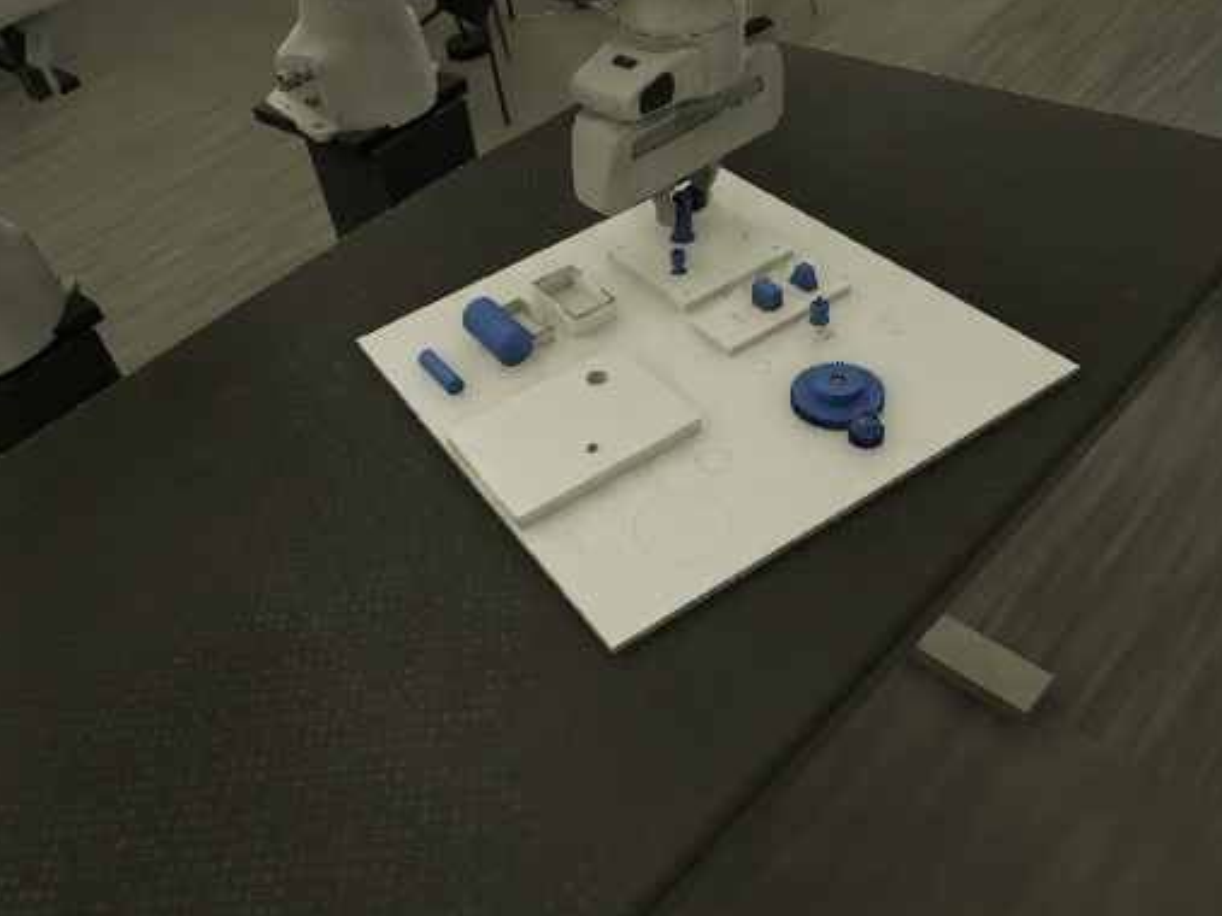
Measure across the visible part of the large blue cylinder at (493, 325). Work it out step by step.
Real span: about 6.6 cm
Endpoints: (470, 302), (526, 358)
Span in pixels = sqrt((526 - 470)^2 + (358 - 302)^2) = 79 px
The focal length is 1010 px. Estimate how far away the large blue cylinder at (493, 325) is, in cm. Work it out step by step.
Distance = focal length * real span / span in pixels = 1010 * 6.6 / 79 = 84.4 cm
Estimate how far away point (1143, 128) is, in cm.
87.6
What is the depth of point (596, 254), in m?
0.885
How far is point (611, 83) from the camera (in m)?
0.718
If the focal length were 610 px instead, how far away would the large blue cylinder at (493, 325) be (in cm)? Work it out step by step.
Distance = focal length * real span / span in pixels = 610 * 6.6 / 79 = 51.0 cm
